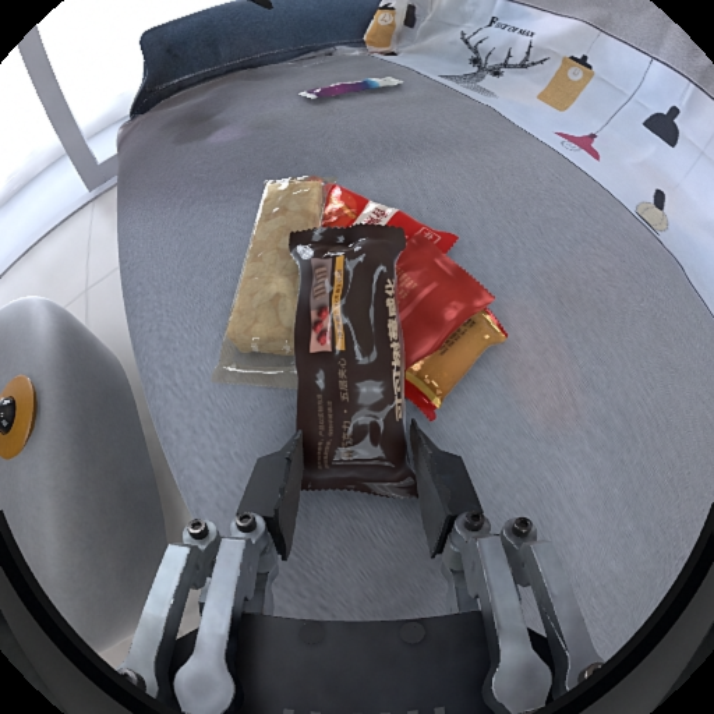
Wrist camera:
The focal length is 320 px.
camera to the dark wrapped snack bar at (368, 361) distance pls
(a) 0.22 meters (b) 0.12 meters (c) 0.07 meters
b
Camera distance of the point at (364, 624)?
(a) 0.21 meters (b) 0.02 meters (c) 0.05 meters (d) 0.10 meters
c
How far away does the point at (456, 564) sit from the point where this was shot?
(a) 0.11 meters (b) 0.07 meters
b
